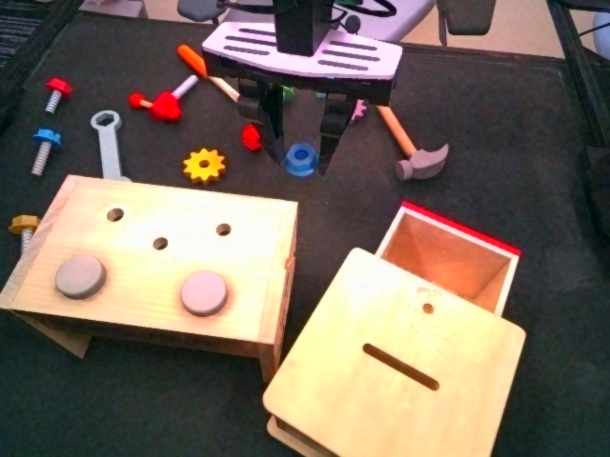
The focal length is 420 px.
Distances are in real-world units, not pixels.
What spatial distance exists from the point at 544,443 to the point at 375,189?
1.035ft

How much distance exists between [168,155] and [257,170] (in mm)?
123

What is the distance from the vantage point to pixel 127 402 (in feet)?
1.285

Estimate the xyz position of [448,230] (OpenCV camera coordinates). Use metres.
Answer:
(0.132, 0.002, 0.388)

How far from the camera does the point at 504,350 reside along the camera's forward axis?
0.314 meters

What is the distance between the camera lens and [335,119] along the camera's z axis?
0.327 metres

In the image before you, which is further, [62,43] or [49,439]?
[62,43]

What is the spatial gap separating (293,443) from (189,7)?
1.050 meters

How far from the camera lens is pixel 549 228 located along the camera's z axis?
507 mm

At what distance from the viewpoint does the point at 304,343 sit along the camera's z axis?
314 mm

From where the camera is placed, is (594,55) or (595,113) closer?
(595,113)

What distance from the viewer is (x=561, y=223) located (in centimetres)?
51.2

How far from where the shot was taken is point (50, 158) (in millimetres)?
551

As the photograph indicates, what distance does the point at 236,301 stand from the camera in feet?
1.022

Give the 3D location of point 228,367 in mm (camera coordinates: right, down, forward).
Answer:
(-75, 136, 410)

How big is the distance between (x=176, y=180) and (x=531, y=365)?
0.452m

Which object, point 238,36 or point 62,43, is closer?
point 238,36
